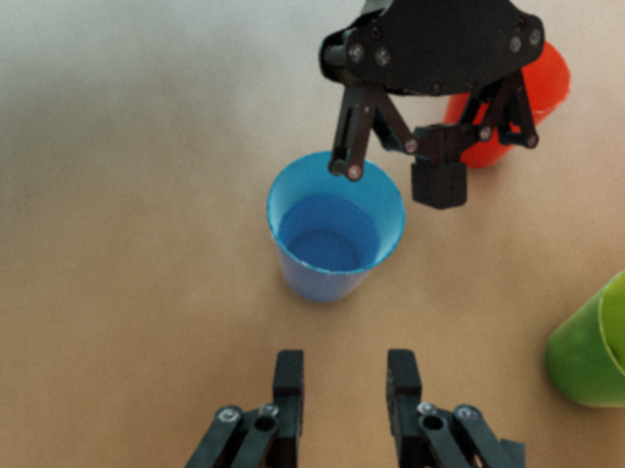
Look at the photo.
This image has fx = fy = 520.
Input: The blue plastic cup at 364,219 vs the green plastic cup at 604,362: how much deeper into the scene is the first? Reply in plain English.
Output: Subtracting the depth of the green plastic cup at 604,362 from that of the blue plastic cup at 364,219 gives 57 millimetres.
Input: Depth check: is the spot at 352,410 in front of the spot at 579,86 from the camera's point of view? Reply YES or NO.
Output: YES
Input: Which object, the spot at 166,419 or the spot at 601,192, has more distance to the camera? Reply in plain English.
Output: Of the pair the spot at 166,419 and the spot at 601,192, the one farther out is the spot at 601,192.
